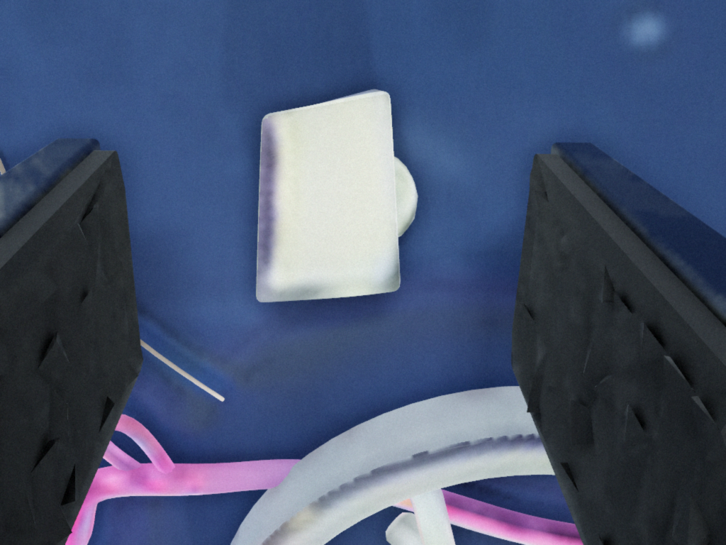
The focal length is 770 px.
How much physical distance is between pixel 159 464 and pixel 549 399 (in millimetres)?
66

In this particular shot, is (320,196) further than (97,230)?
Yes

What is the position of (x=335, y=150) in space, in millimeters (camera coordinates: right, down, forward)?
(-3, -13, 84)

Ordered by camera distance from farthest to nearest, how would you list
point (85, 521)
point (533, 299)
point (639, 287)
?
point (85, 521)
point (533, 299)
point (639, 287)

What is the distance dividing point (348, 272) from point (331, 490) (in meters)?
0.032

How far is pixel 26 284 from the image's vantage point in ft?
0.165

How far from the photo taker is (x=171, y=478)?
0.368 ft

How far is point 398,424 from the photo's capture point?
106 mm

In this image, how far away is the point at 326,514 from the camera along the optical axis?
103 millimetres

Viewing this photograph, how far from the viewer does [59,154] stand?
68 millimetres

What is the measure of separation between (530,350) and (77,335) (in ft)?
0.136

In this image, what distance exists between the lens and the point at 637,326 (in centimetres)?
4.9

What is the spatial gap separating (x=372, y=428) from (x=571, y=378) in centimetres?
5.1

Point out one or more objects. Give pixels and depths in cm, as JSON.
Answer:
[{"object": "thin beige strip", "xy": [162, 359], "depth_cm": 10.7}, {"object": "pink wavy strand", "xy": [240, 476], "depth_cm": 11.3}]

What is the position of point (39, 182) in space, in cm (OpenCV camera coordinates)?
(-2.6, -0.7, 6.1)

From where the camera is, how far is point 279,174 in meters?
0.085

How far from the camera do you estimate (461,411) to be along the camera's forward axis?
105mm

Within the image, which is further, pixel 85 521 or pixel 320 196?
pixel 85 521
